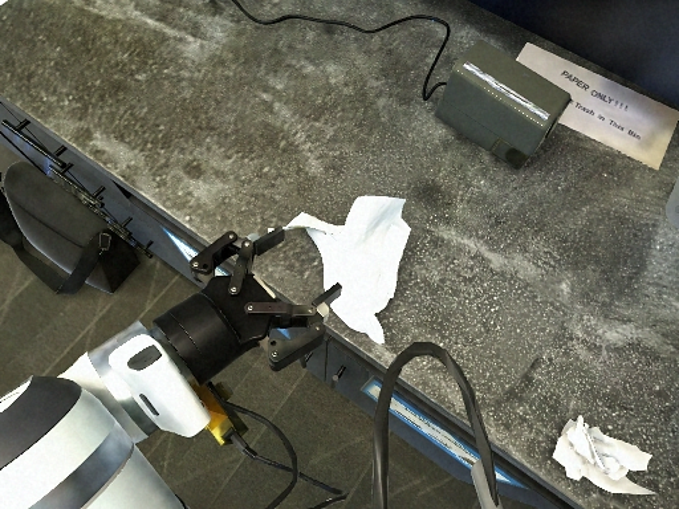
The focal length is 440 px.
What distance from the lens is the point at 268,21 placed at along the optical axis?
73.5 cm

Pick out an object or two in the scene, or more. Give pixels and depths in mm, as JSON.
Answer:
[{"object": "small crumpled white paper", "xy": [580, 443], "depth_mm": 472}, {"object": "large twisted white paper", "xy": [369, 267], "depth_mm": 538}, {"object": "shoulder bag", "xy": [35, 207], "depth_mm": 1272}]

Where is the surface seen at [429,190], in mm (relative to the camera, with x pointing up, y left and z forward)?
(93, -130, 632)

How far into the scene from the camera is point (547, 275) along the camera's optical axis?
589 millimetres

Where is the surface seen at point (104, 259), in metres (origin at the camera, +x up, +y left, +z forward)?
(-0.014, 0.714, 1.323)

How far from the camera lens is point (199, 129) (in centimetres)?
65.7

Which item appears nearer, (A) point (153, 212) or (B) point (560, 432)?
(B) point (560, 432)

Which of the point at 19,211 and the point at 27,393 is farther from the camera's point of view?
the point at 19,211

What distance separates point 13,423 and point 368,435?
3.892 ft

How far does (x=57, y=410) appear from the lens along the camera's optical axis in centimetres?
25.1

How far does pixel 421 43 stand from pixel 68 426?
0.732 meters

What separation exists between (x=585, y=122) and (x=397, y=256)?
40.1 centimetres

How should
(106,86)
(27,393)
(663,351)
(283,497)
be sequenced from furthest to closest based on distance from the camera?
(106,86)
(663,351)
(283,497)
(27,393)

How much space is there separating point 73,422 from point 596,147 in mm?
739

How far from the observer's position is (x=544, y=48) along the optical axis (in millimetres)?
746

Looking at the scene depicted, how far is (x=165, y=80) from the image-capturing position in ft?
2.262

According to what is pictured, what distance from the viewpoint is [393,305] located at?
1.852ft

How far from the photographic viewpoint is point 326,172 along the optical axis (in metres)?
0.636
